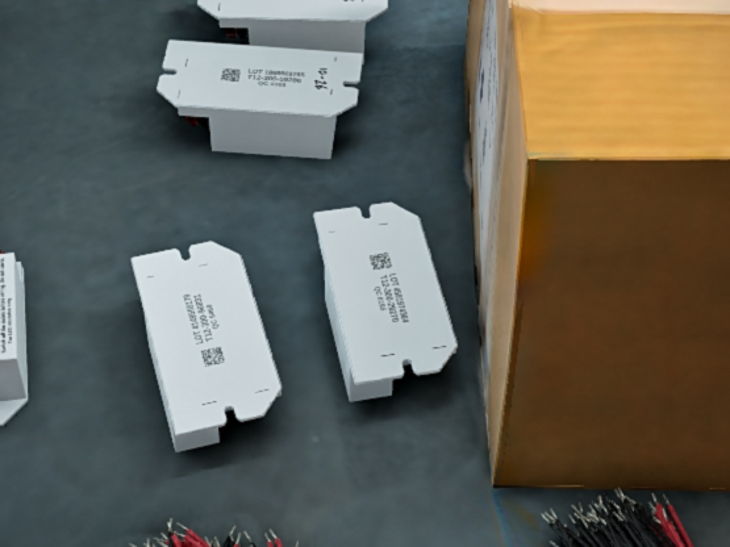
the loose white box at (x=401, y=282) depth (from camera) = 60.2 centimetres
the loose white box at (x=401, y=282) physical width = 4.5 centimetres
